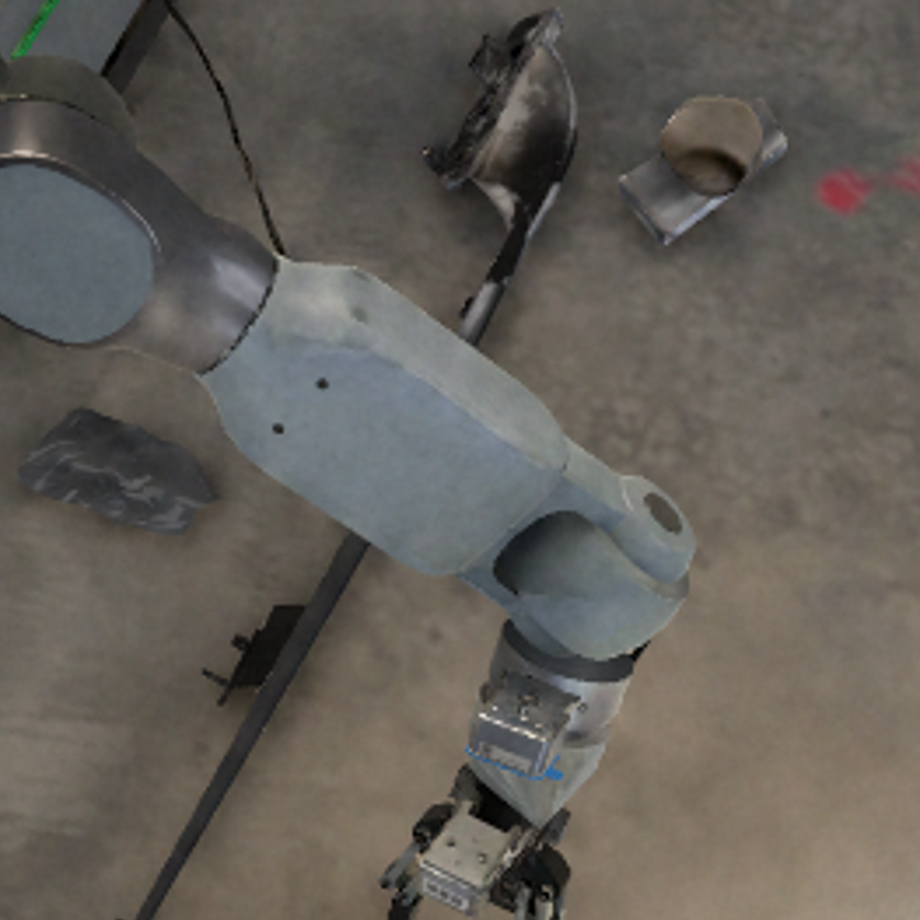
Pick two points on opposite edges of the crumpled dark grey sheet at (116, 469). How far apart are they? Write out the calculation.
True size ≈ 12.5 cm
Edges: (40, 440), (205, 503)
Size in pixels = √((205 − 40)² + (503 − 440)²) = 177 px
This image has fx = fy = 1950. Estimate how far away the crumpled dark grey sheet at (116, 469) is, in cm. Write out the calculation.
Distance = focal length × true size ÷ size in pixels = 1950 × 12.5 ÷ 177 = 137.7 cm
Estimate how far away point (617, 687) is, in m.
1.048
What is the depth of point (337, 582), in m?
1.285
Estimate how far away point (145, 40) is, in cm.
139.8
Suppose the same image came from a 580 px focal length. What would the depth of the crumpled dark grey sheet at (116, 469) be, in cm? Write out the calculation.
Distance = focal length × true size ÷ size in pixels = 580 × 12.5 ÷ 177 = 41.0 cm
